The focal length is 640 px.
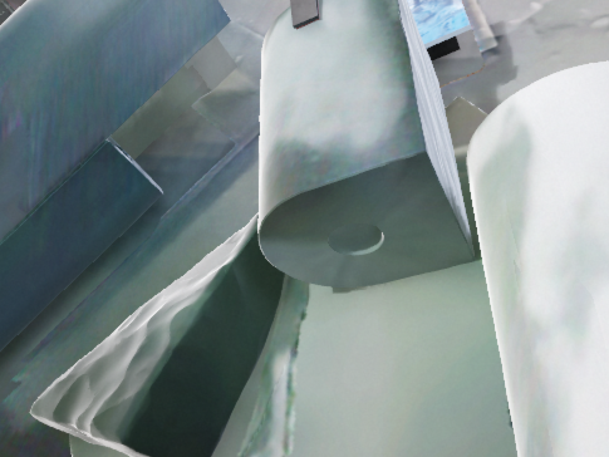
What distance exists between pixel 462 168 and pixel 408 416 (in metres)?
0.24

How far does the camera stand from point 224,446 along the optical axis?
1.854 feet

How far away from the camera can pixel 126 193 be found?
2.833 ft

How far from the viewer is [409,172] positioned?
45.5cm

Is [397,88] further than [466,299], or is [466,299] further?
[466,299]

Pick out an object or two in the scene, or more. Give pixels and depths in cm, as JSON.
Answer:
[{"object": "grey-green block", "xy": [361, 197], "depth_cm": 47.7}, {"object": "long rounded block", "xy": [50, 70], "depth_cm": 73.2}, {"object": "dark green wedge", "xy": [183, 360], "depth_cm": 51.7}]

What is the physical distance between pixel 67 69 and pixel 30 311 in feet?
1.15

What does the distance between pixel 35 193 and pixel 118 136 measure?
0.24 meters

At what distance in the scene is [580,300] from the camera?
0.34 meters

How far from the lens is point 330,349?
1.874 feet

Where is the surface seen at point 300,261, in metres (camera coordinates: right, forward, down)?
(-0.003, 0.549, 0.028)

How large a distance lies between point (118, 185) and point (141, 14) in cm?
22.6

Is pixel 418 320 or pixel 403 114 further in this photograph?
pixel 418 320

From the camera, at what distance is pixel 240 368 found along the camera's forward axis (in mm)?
572

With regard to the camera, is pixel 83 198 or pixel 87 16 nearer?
pixel 87 16

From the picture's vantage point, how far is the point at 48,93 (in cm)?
73.9

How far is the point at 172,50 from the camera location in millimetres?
800

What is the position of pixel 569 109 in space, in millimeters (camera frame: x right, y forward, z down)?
(162, 400, -73)
